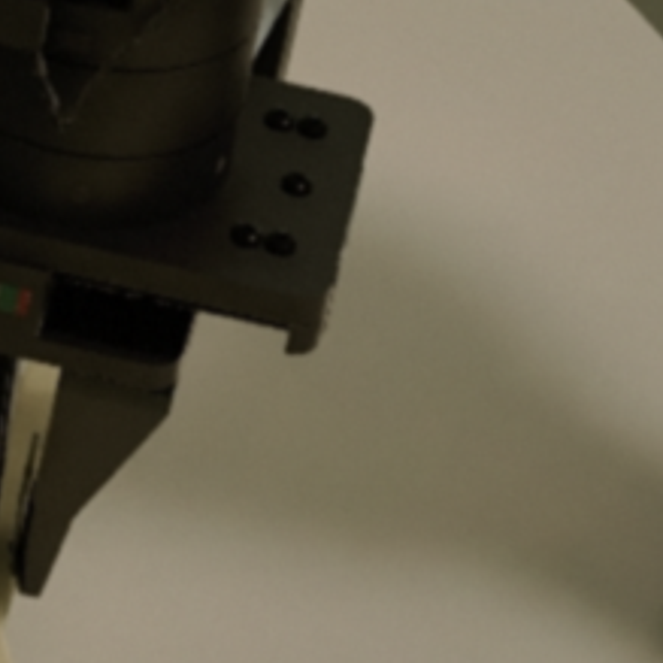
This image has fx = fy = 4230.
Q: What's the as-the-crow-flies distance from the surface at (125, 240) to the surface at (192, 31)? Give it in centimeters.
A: 4.1 cm.
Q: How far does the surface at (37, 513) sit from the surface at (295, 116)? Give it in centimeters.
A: 8.7 cm.
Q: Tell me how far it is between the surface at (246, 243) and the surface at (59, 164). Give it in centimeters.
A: 3.6 cm.
